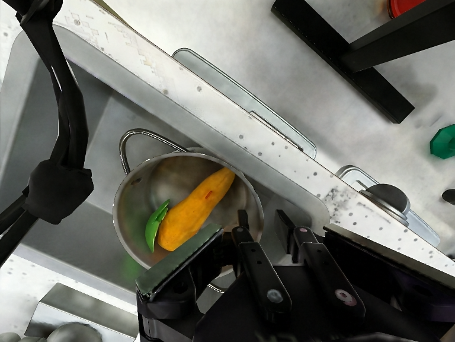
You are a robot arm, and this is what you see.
* **gripper-frame offset to the carrot toy at 188,211 (millimetres; positive means right and up and forward):** (-69, +3, +9)
* **claw tip to the surface at 57,227 distance (millimetres):** 199
* **TCP centering move for the oven knob at 394,203 (millimetres; positive means right and up):** (+150, +5)
* **lateral correction for the surface at 393,198:** right
* **range to the surface at 166,168 from gripper tips (millimetres):** 115
* **the surface at 393,198 vertical misalignment, end effector frame (millimetres; positive means up):** +10
* **end effector to the oven knob at 394,203 axial (millimetres):** 26
